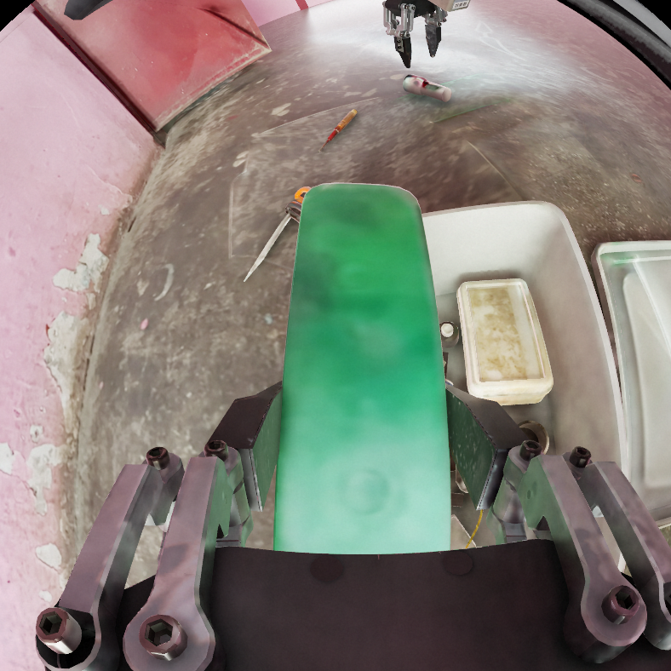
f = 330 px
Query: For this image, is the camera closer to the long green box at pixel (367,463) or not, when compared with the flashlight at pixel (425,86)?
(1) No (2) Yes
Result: 2
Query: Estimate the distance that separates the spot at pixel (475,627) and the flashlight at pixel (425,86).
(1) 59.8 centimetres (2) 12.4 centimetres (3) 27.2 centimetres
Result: 1
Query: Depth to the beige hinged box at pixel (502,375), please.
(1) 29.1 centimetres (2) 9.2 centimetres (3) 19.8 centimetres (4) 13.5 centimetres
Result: 3
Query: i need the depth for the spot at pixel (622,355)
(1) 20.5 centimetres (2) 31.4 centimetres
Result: 1
